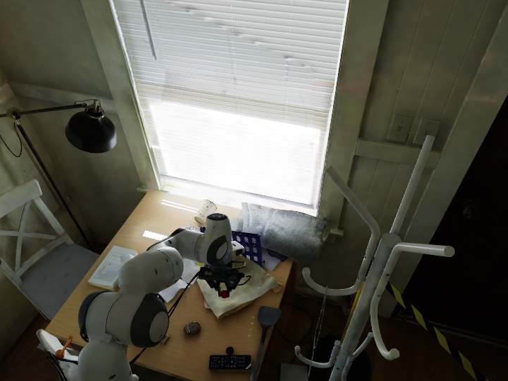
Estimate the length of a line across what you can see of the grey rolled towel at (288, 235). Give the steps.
Real span ≈ 43.1 cm
Opposite edges: (237, 224), (323, 243)
Apparent span = √((323 − 237)² + (243 − 224)²) = 88 px
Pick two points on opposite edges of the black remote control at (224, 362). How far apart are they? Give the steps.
Real span ≈ 15.7 cm
Opposite edges: (209, 362), (250, 362)
Apparent span = 250 − 209 = 41 px
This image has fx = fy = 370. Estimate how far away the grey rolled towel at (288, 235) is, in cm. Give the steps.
Distance = focal length × real span / apparent span = 370 × 43.1 / 88 = 181.2 cm
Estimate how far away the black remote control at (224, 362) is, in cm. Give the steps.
Distance = focal length × real span / apparent span = 370 × 15.7 / 41 = 141.7 cm
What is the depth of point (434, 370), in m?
2.133
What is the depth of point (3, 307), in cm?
217.4
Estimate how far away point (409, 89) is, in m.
1.307
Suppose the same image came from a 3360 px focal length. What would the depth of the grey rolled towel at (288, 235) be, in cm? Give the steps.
Distance = focal length × real span / apparent span = 3360 × 43.1 / 88 = 1645.6 cm
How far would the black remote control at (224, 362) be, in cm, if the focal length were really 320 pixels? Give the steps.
Distance = focal length × real span / apparent span = 320 × 15.7 / 41 = 122.5 cm
